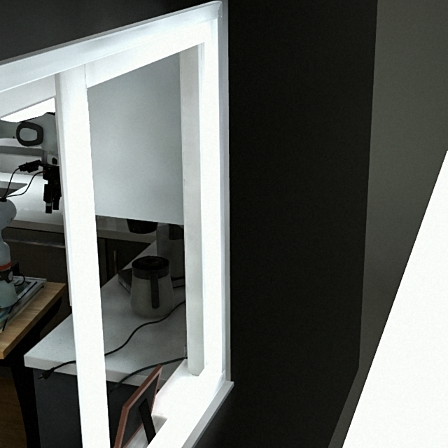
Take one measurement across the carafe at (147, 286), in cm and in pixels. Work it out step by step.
Real size ~ 14.0 cm
Endpoints: (131, 286), (172, 286)
Apparent size = 172 - 131 = 41 px
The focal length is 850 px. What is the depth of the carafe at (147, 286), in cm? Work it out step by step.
Depth = focal length * real size / apparent size = 850 * 14.0 / 41 = 290.2 cm
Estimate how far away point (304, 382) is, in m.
3.177
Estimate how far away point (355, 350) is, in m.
4.321
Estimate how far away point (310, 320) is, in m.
3.156
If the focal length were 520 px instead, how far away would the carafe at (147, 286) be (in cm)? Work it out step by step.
Depth = focal length * real size / apparent size = 520 * 14.0 / 41 = 177.6 cm
